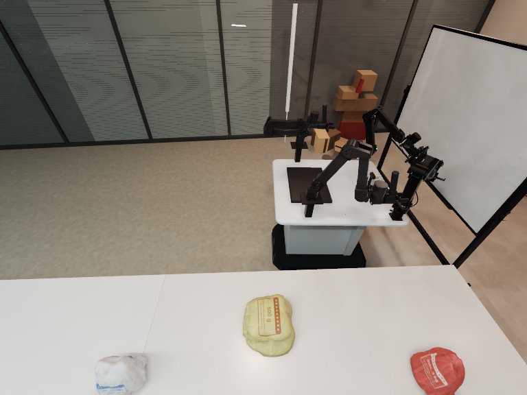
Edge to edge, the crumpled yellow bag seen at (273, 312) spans 194 millimetres.
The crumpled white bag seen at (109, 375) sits 735 millimetres from the camera.
